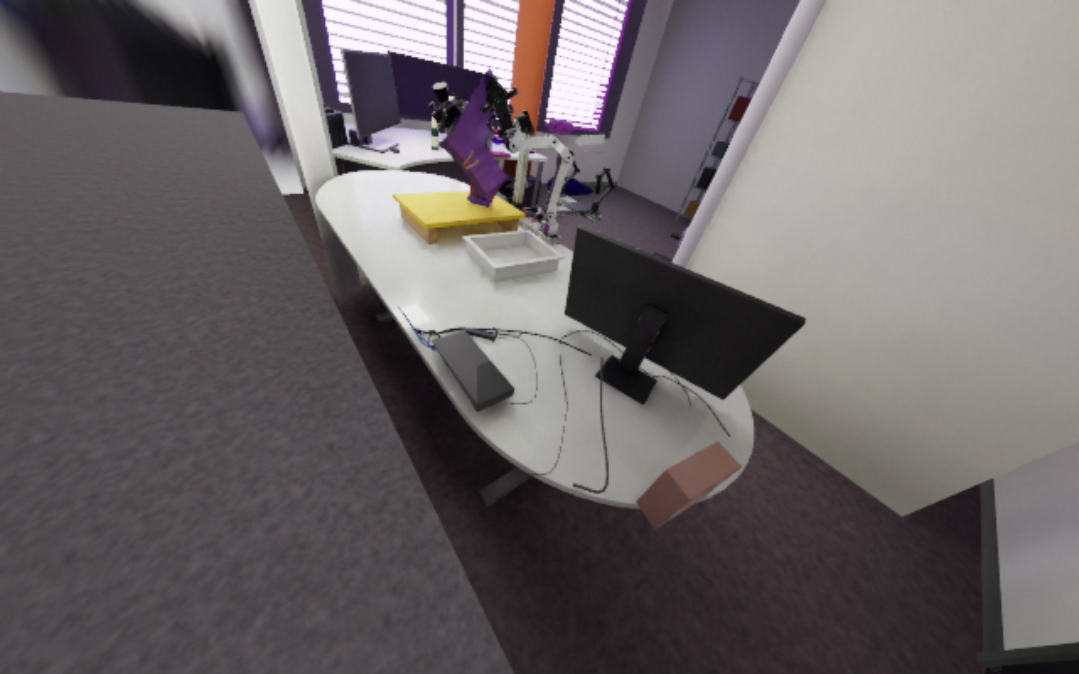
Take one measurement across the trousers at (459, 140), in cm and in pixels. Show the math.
Physical size ≈ 22.5 cm
Opposite edges: (438, 144), (488, 136)
Size in the image = √((488 − 438)² + (144 − 136)²) = 51 px
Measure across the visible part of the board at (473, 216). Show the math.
Physical size ≈ 58.2 cm
Opposite edges: (404, 219), (525, 214)
Size in the image = √((525 − 404)² + (219 − 214)²) = 121 px
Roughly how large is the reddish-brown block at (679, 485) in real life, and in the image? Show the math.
Physical size ≈ 21.3 cm
Opposite edges: (642, 511), (729, 453)
Size in the image = √((729 − 642)² + (511 − 453)²) = 105 px
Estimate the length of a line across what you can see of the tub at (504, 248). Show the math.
Physical size ≈ 36.5 cm
Opposite edges: (473, 260), (556, 249)
Size in the image = √((556 − 473)² + (260 − 249)²) = 84 px
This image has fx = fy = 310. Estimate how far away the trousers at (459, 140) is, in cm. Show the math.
Distance from the camera = focal length × physical size ÷ size in the image = 310 × 22.5 ÷ 51 = 136.8 cm
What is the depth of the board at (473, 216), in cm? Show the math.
Distance from the camera = focal length × physical size ÷ size in the image = 310 × 58.2 ÷ 121 = 149.1 cm
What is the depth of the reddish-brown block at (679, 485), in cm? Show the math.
Distance from the camera = focal length × physical size ÷ size in the image = 310 × 21.3 ÷ 105 = 62.9 cm
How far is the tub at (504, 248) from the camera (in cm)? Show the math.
Distance from the camera = focal length × physical size ÷ size in the image = 310 × 36.5 ÷ 84 = 134.7 cm
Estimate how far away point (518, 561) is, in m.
1.18
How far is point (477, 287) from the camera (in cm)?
120.1
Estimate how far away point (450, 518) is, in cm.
125.3
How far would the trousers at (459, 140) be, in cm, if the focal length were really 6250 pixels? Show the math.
Distance from the camera = focal length × physical size ÷ size in the image = 6250 × 22.5 ÷ 51 = 2757.4 cm
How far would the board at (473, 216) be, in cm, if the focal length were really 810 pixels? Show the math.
Distance from the camera = focal length × physical size ÷ size in the image = 810 × 58.2 ÷ 121 = 389.6 cm
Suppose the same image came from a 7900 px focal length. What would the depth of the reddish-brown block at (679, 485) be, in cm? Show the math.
Distance from the camera = focal length × physical size ÷ size in the image = 7900 × 21.3 ÷ 105 = 1602.6 cm
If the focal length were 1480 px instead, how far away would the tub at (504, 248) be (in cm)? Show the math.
Distance from the camera = focal length × physical size ÷ size in the image = 1480 × 36.5 ÷ 84 = 643.1 cm
